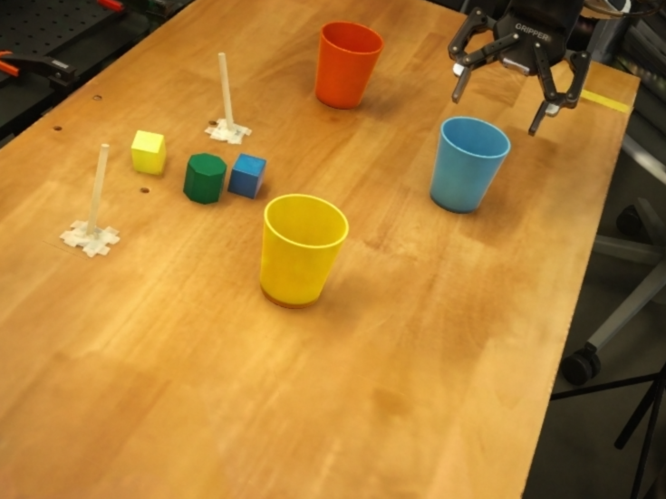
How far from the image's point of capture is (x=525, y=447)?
91.0cm

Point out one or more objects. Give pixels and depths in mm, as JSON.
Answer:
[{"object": "blue cube", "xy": [244, 168], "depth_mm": 1090}, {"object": "yellow block", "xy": [150, 149], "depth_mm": 1082}, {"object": "orange cup", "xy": [347, 64], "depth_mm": 1237}, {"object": "blue cup", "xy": [453, 188], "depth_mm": 1142}, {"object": "green octagonal block", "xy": [207, 177], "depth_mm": 1057}, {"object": "yellow cup", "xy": [313, 227], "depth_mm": 997}]

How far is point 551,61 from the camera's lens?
1.143 meters

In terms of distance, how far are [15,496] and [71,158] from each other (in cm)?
42.8

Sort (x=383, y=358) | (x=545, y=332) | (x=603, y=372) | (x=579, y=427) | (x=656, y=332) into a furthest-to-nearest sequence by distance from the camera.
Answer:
(x=656, y=332)
(x=603, y=372)
(x=579, y=427)
(x=545, y=332)
(x=383, y=358)

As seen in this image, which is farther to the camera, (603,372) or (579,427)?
(603,372)

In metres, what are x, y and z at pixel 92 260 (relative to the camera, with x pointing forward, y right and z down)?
(0.977, -0.223, 0.010)

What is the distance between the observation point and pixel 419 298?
103.7 centimetres

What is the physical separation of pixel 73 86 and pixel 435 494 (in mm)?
704

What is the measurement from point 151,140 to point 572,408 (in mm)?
1255

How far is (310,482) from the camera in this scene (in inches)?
32.71

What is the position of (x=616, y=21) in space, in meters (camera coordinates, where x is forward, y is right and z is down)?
(1.944, 0.523, -0.421)

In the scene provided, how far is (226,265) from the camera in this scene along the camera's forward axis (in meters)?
1.012

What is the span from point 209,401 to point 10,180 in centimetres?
33.6

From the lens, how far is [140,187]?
1.078m

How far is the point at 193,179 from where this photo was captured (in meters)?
1.062

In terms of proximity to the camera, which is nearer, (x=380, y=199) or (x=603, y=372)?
(x=380, y=199)

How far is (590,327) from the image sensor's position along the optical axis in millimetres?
2287
